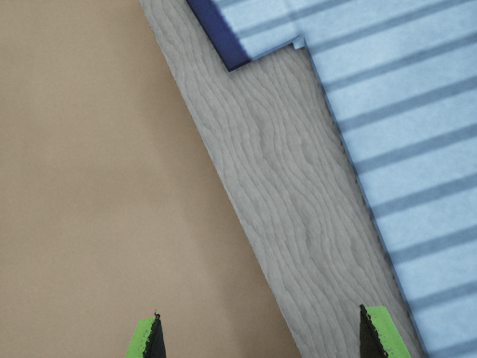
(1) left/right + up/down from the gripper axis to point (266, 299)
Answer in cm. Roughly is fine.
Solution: Right: 1cm, down: 8cm
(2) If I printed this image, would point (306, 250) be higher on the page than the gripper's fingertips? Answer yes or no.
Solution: Yes
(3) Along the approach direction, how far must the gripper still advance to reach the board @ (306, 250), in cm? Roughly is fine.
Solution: 7cm
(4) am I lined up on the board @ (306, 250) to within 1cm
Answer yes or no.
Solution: No
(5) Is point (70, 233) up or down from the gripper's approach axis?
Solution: Down
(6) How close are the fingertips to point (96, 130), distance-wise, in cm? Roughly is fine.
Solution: 26cm
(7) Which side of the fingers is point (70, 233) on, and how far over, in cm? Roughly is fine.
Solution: Left: 16cm
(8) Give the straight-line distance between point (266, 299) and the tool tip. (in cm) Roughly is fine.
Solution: 16cm
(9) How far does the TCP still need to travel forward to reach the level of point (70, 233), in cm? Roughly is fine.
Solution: 17cm
